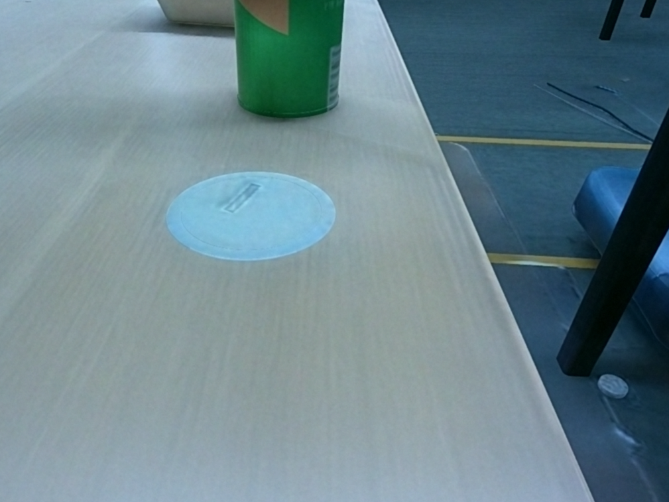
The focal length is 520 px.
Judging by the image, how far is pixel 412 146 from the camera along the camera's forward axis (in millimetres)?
288

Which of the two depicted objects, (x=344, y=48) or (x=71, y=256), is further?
(x=344, y=48)

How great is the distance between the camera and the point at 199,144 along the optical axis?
0.917 feet

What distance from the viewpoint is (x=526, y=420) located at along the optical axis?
14.4cm

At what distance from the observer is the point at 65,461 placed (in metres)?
0.12

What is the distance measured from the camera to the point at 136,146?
10.81 inches

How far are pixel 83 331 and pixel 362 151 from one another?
0.17 metres

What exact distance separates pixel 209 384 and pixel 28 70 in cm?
34.0

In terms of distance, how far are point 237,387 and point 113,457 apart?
0.121 ft

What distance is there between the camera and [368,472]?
128mm

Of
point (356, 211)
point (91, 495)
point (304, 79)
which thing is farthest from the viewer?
point (304, 79)

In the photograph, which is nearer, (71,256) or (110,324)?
(110,324)

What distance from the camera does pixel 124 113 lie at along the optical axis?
0.31m

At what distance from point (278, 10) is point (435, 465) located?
0.24 m

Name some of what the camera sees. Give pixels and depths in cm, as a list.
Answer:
- round disc (203, 215): 22.0 cm

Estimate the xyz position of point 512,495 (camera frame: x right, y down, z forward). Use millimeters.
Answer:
(42, 58, 126)

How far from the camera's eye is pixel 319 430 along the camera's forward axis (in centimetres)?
13.7

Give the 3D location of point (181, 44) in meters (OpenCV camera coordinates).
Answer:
(-0.131, -0.176, 0.440)
